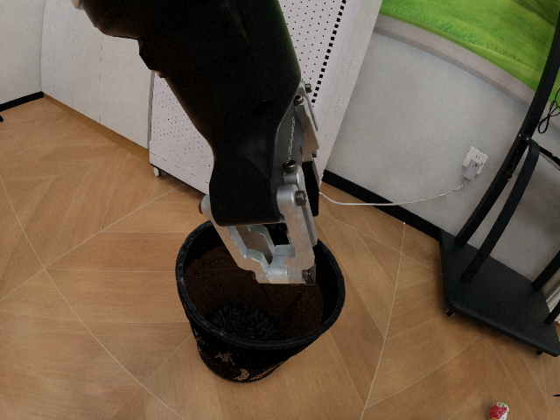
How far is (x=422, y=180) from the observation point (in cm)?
96.6

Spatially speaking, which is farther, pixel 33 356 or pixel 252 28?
pixel 33 356

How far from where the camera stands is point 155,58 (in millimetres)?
63

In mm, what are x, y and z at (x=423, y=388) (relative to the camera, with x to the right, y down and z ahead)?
(354, 438, 468)

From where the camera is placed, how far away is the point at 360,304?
657 millimetres

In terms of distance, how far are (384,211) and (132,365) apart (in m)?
1.072

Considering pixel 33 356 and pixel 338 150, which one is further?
pixel 338 150

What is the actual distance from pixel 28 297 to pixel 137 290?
0.299 metres

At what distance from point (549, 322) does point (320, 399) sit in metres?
1.010

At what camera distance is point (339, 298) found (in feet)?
1.089

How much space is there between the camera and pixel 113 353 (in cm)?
39.0

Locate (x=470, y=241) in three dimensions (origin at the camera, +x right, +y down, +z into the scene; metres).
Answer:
(0.859, 0.144, 0.956)

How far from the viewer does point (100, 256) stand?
557mm

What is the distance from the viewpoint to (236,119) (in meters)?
0.082

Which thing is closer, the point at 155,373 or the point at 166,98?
the point at 155,373

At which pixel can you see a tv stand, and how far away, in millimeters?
(481,278), 730 millimeters

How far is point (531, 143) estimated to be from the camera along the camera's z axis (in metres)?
0.515

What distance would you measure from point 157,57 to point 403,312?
2.611 feet
